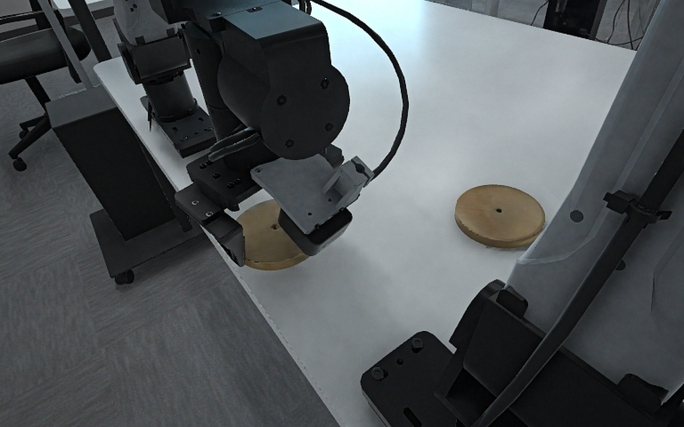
Give the depth of the light wooden disc @ (476, 214) relative to the camera. In mm, please. 434 mm
Judge whether the point at (156, 0) lies more than 500 mm away from the camera. no
Can you tell how far the point at (460, 418) is from the camera in mm? 206 mm
is the camera less than 1000 mm away from the point at (528, 89) yes
Judging from the image, how far is the point at (156, 0) from the light wooden disc @ (476, 214) in mm? 345 mm
Give me the depth of the point at (79, 366). In mm, please. 1165 mm
The point at (196, 31) closer than 500 mm to the lens? yes
